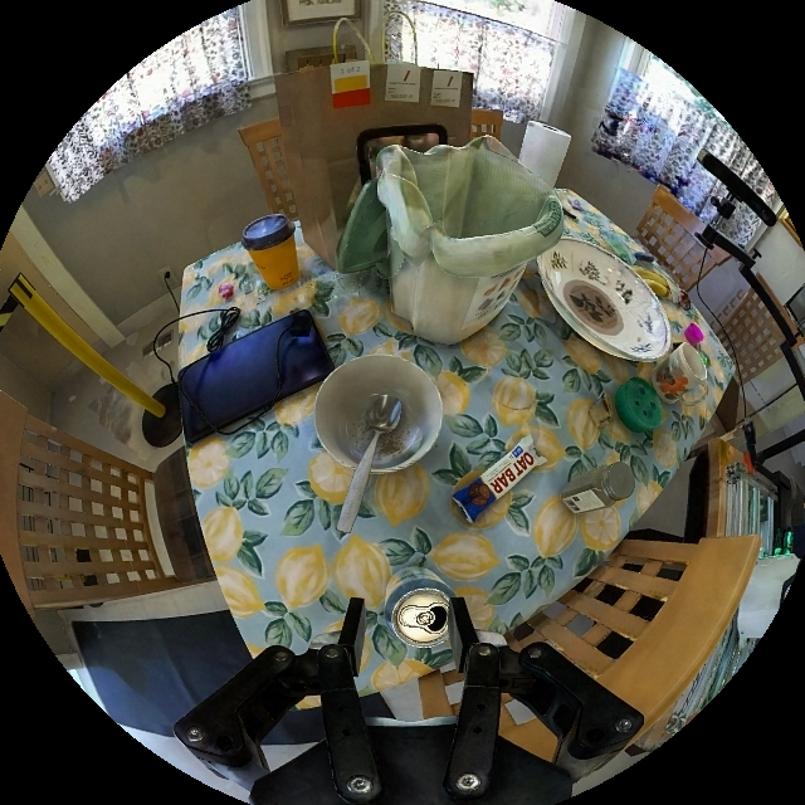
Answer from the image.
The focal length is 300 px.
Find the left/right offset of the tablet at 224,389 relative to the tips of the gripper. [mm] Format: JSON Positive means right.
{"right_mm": -272}
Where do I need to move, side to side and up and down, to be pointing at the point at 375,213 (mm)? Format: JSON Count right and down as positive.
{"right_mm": -38, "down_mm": -352}
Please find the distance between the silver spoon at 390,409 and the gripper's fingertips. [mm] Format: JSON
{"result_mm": 282}
